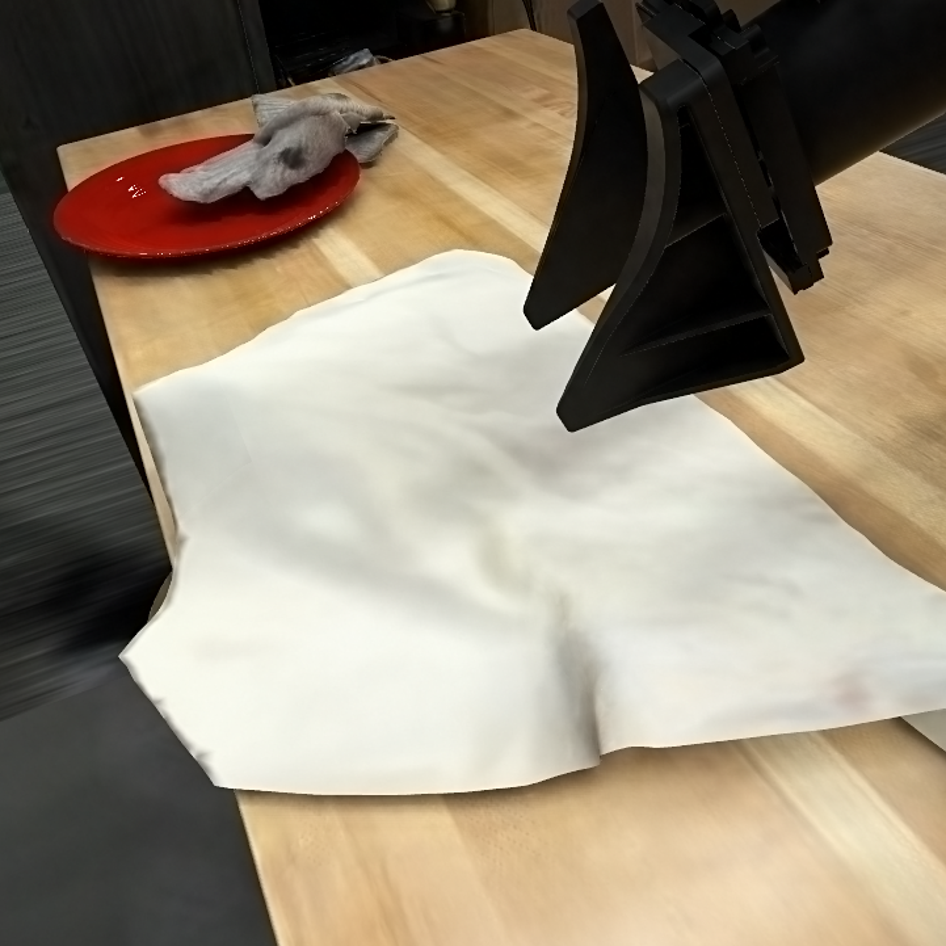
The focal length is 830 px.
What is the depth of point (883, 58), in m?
0.238
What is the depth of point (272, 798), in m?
0.299
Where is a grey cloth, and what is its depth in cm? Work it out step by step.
Location: (257, 163)
Opposite edges: (160, 185), (371, 105)
Span in the image = √((371 − 160)² + (185 − 105)²) = 226 px
True span ≈ 19.7 cm
Distance from the camera = focal length × true span / span in the image = 830 × 19.7 / 226 = 72.3 cm
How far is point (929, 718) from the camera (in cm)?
28.6
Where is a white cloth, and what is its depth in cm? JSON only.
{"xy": [373, 461], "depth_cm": 37.1}
